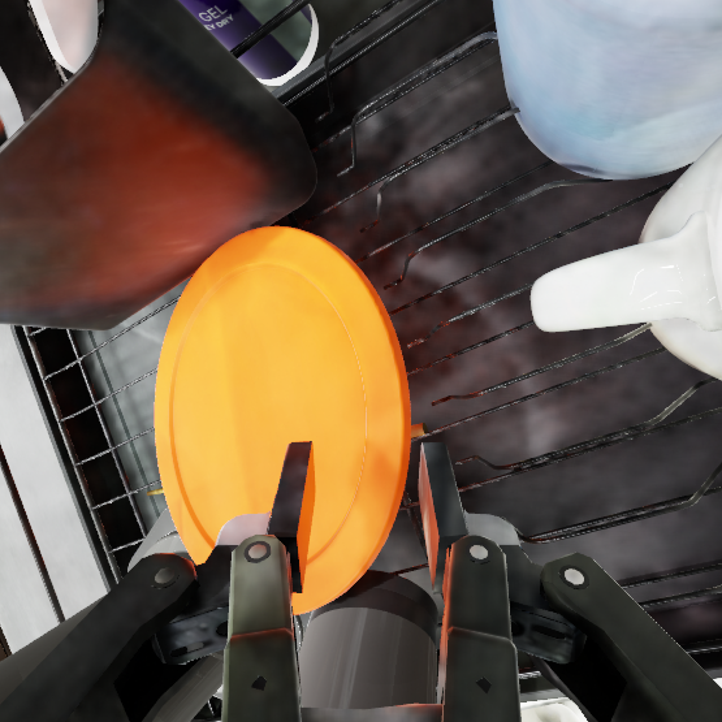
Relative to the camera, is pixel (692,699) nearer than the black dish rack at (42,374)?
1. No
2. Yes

2

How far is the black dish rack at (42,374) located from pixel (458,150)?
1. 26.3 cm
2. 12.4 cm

1

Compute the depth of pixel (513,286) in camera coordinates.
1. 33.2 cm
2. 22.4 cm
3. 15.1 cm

2

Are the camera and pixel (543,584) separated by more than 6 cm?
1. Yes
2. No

1

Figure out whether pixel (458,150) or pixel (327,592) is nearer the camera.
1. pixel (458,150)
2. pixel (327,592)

2

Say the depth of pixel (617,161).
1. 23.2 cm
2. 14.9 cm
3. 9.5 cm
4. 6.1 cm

2

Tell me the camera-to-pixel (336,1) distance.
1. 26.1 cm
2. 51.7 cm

1

